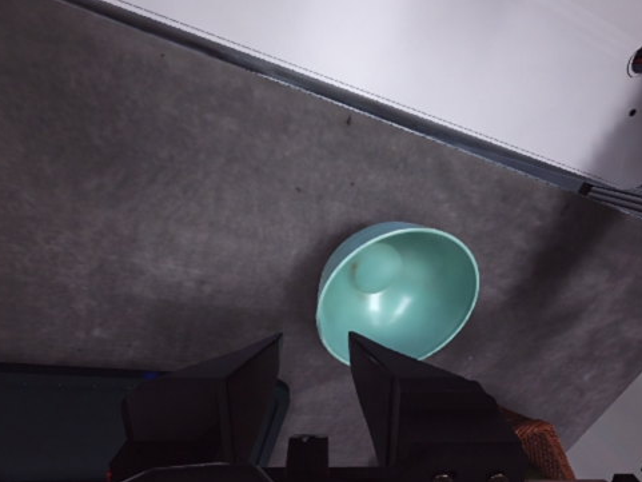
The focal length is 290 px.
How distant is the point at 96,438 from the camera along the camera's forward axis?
27.7cm

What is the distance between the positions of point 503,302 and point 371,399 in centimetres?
26.2

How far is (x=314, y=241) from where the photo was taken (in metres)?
0.236

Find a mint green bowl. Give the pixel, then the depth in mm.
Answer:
(402, 275), 257 mm

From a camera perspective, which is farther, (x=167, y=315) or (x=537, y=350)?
(x=537, y=350)

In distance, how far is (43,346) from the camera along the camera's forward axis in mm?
232

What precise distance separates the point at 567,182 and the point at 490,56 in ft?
4.357

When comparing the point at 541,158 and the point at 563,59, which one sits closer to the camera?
the point at 563,59

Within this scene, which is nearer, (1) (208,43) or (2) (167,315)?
(1) (208,43)

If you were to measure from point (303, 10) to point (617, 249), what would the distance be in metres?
0.383

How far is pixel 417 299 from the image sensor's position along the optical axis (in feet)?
0.833

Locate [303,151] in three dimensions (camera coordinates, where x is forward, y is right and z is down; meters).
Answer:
(0.205, -0.012, -0.064)

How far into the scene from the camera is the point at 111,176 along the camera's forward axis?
190 millimetres

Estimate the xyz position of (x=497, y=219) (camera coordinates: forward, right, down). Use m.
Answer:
(0.260, 0.161, -0.019)

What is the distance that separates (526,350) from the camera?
13.73 inches

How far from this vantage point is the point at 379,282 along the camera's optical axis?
257 millimetres

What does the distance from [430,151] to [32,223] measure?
0.927 feet

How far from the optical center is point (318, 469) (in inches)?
2.42
